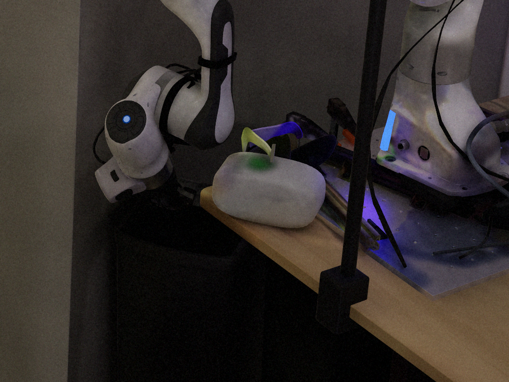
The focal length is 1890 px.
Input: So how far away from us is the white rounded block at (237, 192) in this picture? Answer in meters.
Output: 2.81 m
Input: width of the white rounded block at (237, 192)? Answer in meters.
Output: 0.15 m
